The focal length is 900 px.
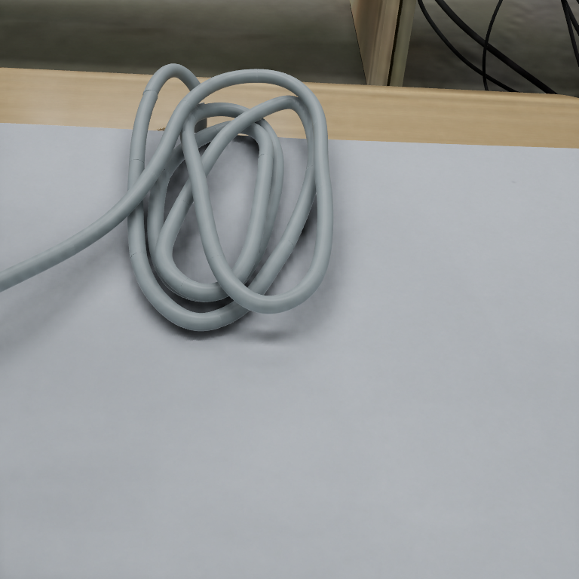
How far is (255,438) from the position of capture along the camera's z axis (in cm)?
29.9

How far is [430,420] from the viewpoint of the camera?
1.019 ft

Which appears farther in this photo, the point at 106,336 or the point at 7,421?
the point at 106,336

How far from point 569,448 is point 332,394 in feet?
0.269

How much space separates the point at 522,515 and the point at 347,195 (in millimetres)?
180

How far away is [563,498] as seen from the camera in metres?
0.289

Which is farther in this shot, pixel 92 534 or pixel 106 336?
pixel 106 336

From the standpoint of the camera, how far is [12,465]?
11.17 inches

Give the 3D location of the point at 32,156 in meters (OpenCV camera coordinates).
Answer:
(-0.120, -0.062, 0.421)

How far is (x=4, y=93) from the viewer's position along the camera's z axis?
0.501 meters

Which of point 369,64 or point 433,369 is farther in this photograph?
point 369,64

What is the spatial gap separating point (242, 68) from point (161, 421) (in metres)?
1.695

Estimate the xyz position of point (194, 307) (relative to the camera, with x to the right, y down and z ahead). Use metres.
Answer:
(-0.037, 0.007, 0.347)

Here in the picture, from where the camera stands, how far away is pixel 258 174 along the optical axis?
397 mm

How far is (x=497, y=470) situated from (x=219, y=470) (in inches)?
3.57

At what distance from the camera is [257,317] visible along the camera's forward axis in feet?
1.132

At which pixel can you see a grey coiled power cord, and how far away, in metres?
(264, 216), 0.373 metres

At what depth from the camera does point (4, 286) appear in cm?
32.0
